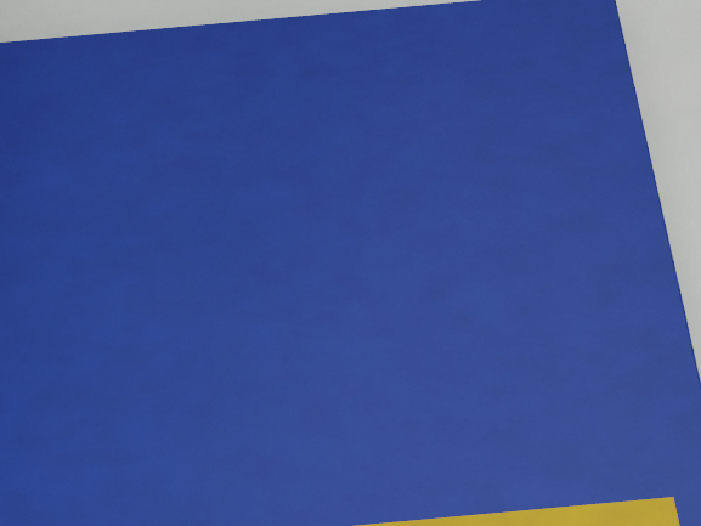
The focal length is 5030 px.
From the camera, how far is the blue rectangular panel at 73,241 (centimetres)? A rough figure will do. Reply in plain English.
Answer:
The depth is 62 cm.
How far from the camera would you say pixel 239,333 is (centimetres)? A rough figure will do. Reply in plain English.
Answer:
61 cm.
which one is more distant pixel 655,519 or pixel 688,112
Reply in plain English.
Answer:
Pixel 688,112 sits farther back.
